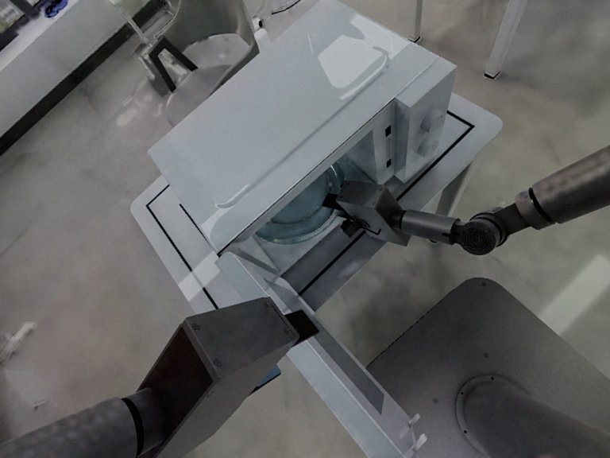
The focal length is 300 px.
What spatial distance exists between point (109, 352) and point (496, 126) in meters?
1.988

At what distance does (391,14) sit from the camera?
1.873m

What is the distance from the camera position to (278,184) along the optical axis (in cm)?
45.1

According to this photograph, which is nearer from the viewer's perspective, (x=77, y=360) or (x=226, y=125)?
(x=226, y=125)

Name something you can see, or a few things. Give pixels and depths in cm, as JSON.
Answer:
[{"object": "white microwave oven", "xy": [349, 57], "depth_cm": 49.3}]

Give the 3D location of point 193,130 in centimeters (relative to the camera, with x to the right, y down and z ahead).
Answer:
(-19.9, -17.7, 53.7)

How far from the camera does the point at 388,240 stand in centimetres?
59.7

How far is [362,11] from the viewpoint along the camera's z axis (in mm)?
1947

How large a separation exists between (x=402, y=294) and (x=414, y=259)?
0.552 ft

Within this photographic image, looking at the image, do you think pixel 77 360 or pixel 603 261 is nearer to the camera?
pixel 603 261

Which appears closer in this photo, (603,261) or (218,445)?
(603,261)

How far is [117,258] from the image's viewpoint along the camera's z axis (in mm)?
1827

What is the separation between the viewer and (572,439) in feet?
1.246

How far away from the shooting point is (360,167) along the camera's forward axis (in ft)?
2.154

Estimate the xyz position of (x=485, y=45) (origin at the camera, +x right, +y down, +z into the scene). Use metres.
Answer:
(0.975, -0.988, 1.622)

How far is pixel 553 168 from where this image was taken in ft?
4.364

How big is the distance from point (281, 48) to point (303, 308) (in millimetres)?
471

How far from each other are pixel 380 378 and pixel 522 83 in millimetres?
1571
